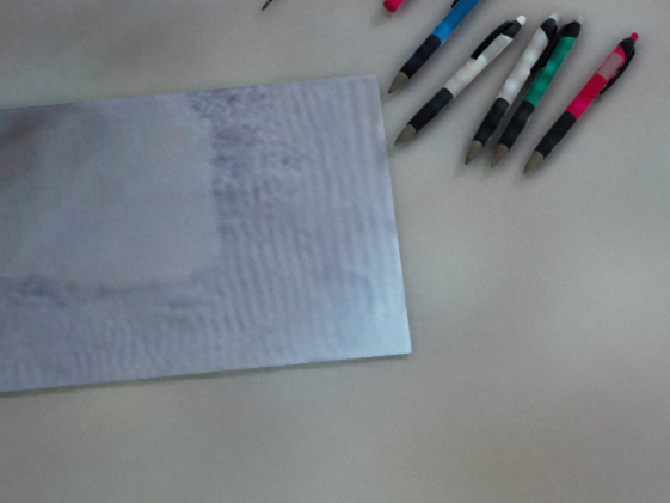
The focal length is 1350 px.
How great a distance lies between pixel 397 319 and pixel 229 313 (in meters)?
0.11

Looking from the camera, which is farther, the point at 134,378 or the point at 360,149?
the point at 360,149

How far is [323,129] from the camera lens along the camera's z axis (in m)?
0.92

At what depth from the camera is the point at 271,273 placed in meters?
0.88

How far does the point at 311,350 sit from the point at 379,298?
2.22 inches

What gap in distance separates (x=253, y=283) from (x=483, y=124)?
0.624 ft

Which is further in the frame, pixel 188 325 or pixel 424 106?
pixel 424 106

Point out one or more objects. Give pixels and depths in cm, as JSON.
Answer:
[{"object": "pink-red pen", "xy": [618, 54], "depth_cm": 93.3}, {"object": "white pen", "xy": [478, 62], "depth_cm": 93.4}, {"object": "blue pen", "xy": [448, 22], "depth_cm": 94.9}, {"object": "green pen", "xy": [566, 32], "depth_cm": 94.3}]

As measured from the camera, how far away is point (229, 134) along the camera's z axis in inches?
36.40

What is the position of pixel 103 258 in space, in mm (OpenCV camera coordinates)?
(-152, 5, 886)

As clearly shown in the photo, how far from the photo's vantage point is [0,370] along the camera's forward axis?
85.3 centimetres

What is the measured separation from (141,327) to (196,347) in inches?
1.51

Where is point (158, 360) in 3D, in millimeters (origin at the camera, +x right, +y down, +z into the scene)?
(-112, 69, 853)

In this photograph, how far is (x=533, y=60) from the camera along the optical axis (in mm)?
935

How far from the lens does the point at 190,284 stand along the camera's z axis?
0.88m

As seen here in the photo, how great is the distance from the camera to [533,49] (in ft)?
3.07

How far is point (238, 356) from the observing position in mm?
852
